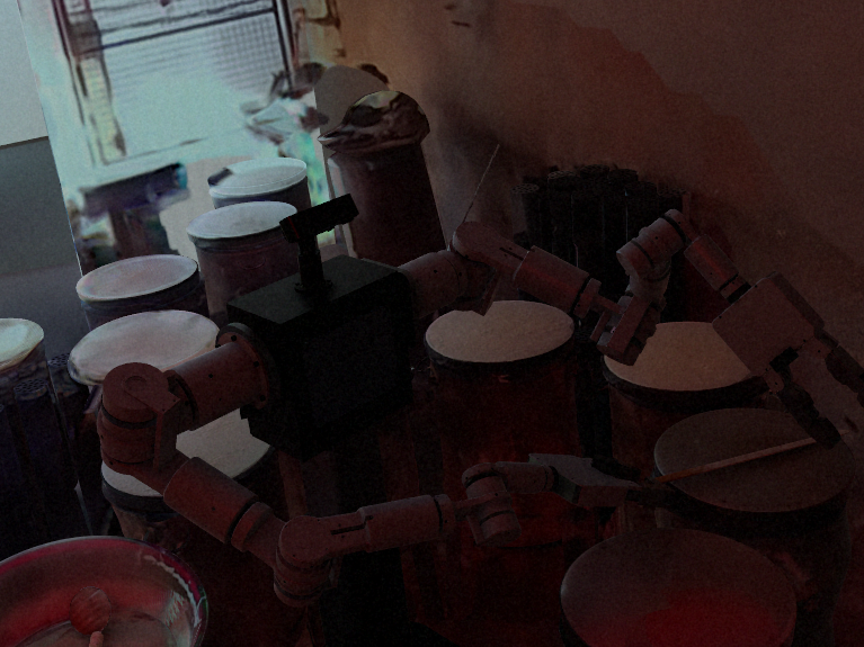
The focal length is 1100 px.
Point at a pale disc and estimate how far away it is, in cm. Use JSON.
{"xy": [546, 325], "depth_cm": 285.1}
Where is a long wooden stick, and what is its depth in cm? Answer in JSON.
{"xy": [756, 454], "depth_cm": 218.8}
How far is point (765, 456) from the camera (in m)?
2.183
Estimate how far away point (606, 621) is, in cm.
180.7
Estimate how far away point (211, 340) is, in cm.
290.7
